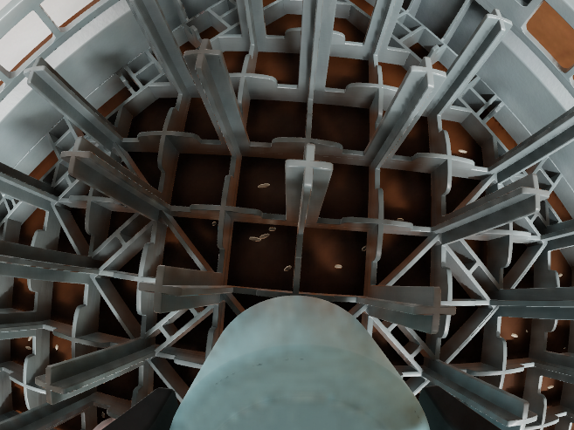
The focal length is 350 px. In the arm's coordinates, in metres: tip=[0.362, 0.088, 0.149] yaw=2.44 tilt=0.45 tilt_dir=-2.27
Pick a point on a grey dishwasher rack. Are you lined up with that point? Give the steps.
Grey dishwasher rack: at (562, 136)
Spot straight below the gripper: (291, 351)
Error right in the picture ≈ 0.119 m
Error up in the picture ≈ 0.090 m
Picture right, in the arm's axes = (cos(yaw), sin(yaw)) = (cos(2.44), sin(2.44)) = (-0.764, 0.645)
Picture up, in the arm's axes = (-sin(yaw), cos(yaw)) = (-0.645, -0.764)
Move = error right * picture right + error up * picture up = 0.119 * (-0.764, 0.645) + 0.090 * (-0.645, -0.764) = (-0.149, 0.008) m
New position = tip + move = (0.362, 0.088) + (-0.149, 0.008) = (0.213, 0.096) m
Length of the move = sqrt((-0.149)^2 + 0.008^2) = 0.149 m
Lined up (within 0.02 m)? 0.149 >= 0.02, so no
